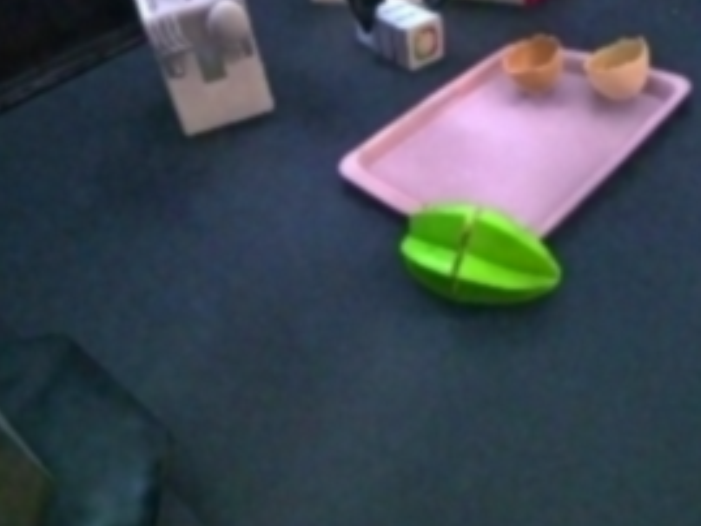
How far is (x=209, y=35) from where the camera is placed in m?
0.423

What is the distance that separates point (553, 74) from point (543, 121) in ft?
0.122

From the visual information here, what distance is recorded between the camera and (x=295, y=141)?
45.0cm

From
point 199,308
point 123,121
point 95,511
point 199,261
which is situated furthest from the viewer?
point 123,121

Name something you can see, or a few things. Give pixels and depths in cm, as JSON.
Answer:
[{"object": "knife holder", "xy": [241, 84], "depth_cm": 46.0}]

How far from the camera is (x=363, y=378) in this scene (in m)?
0.286

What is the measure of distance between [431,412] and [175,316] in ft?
0.501

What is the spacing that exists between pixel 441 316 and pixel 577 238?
91mm

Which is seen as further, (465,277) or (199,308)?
(199,308)

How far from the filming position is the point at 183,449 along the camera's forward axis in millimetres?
275

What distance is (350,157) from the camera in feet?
1.311

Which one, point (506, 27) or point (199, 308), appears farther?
point (506, 27)

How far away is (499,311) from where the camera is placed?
0.301 meters

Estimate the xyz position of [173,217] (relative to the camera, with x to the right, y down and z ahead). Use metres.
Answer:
(-0.118, -0.031, 0.405)

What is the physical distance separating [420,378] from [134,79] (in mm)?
454

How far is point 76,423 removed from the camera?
247mm

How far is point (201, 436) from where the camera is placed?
0.913ft

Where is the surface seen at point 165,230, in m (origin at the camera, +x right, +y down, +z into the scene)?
(-0.120, -0.022, 0.396)
